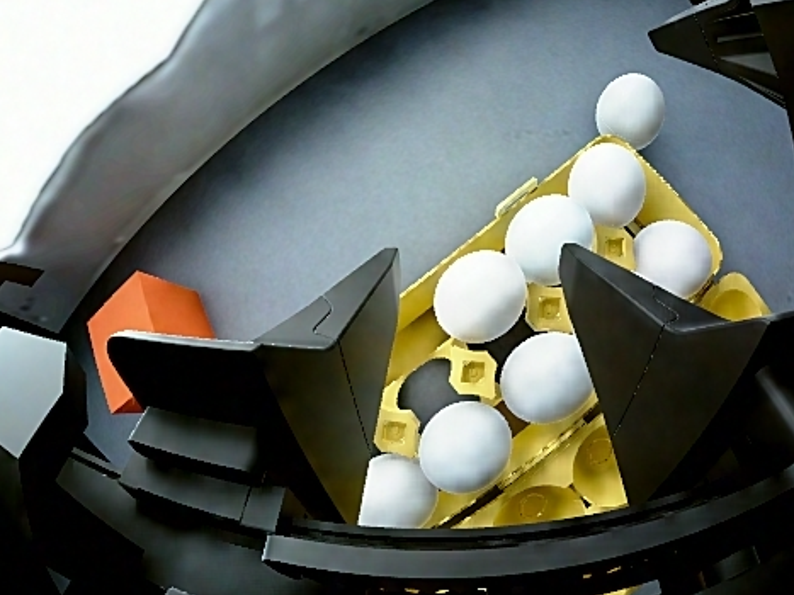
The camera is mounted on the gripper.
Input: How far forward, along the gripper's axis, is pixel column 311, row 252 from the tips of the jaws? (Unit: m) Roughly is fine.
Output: 0.09m
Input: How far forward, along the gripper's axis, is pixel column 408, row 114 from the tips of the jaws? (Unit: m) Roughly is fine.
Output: 0.15m
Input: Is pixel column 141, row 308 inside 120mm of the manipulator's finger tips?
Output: Nope
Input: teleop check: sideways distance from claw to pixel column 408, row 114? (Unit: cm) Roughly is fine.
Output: 3cm left
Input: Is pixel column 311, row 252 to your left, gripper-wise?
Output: Yep
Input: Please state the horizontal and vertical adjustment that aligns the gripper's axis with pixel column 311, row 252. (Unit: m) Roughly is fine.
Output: 0.09m left; 0.05m down
